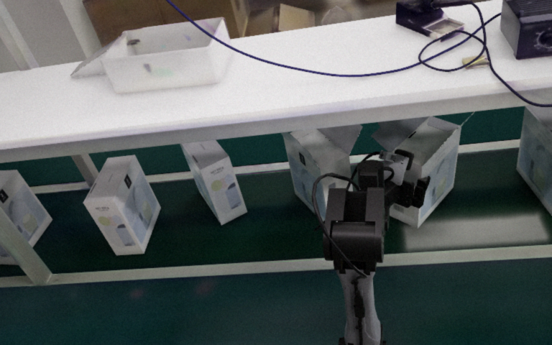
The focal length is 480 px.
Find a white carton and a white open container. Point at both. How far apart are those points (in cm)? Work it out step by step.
White carton: at (113, 210), depth: about 126.3 cm
White open container: at (178, 55), depth: about 105.2 cm
Offset in the image plane: about 41.6 cm
Depth offset = 126.3 - 105.2 = 21.1 cm
Distance = sqrt(offset in the image plane^2 + depth offset^2) = sqrt(41.6^2 + 21.1^2) = 46.6 cm
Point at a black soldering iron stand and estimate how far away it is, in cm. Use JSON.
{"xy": [413, 15], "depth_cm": 108.1}
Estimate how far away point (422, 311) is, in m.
1.07
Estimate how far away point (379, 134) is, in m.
1.19
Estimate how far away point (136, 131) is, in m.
1.02
